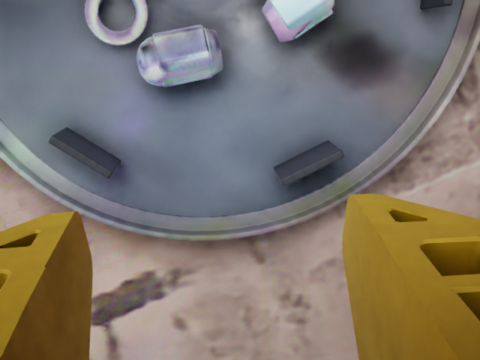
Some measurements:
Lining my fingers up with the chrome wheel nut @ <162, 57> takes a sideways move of 0.6in to the left.
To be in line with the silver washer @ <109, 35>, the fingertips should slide 1.4in to the left.
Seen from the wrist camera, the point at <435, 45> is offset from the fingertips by 3.4in to the right.
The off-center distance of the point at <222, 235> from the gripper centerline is 0.1in to the right.
